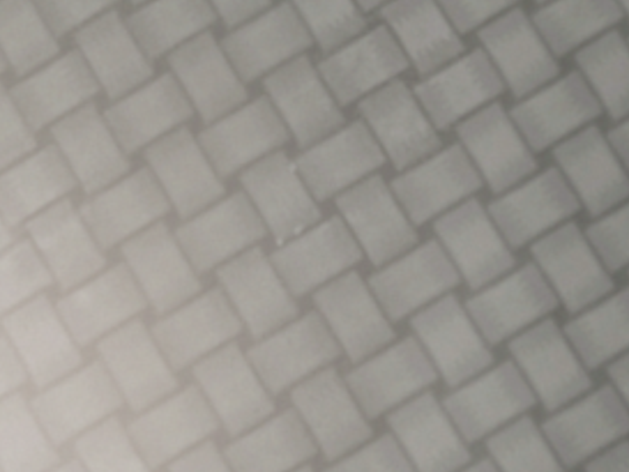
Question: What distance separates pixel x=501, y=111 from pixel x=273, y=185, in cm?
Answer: 3.5 centimeters

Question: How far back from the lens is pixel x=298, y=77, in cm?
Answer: 17.8 centimeters

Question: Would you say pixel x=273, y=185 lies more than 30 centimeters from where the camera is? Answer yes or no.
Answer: no

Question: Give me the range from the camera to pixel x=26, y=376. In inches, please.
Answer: 7.0 inches

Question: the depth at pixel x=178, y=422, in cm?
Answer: 17.6 centimeters

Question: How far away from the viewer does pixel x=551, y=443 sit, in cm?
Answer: 17.3 centimeters

